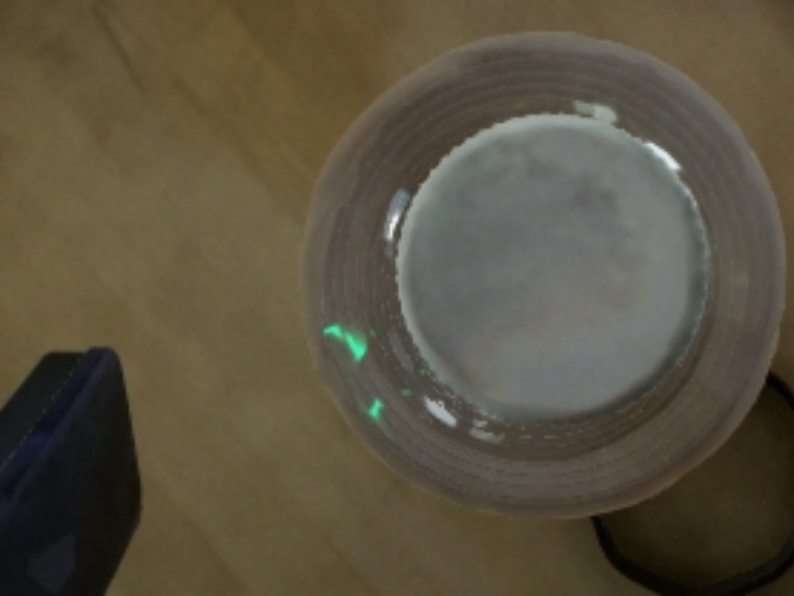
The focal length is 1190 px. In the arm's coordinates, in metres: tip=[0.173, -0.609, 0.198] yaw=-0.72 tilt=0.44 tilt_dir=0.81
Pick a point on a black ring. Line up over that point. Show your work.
Black ring: pixel (669, 588)
Going straight down, the gripper lands at: (529, 329)
Error right in the image ~ 0.034 m
Error up in the image ~ -0.063 m
Image right, in the arm's axes = (cos(yaw), sin(yaw)) = (cos(-0.72), sin(-0.72)) = (0.752, -0.659)
Image up, in the arm's axes = (-sin(yaw), cos(yaw)) = (0.659, 0.752)
Move = error right * image right + error up * image up = 0.034 * (0.752, -0.659) + (-0.063) * (0.659, 0.752) = (-0.016, -0.070) m
Goal = tip + move = (0.173, -0.609) + (-0.016, -0.070) = (0.157, -0.679) m
Distance to move = sqrt((-0.016)**2 + (-0.070)**2) = 0.072 m
Already lined up (within 0.02 m)? 0.072 >= 0.02, so no
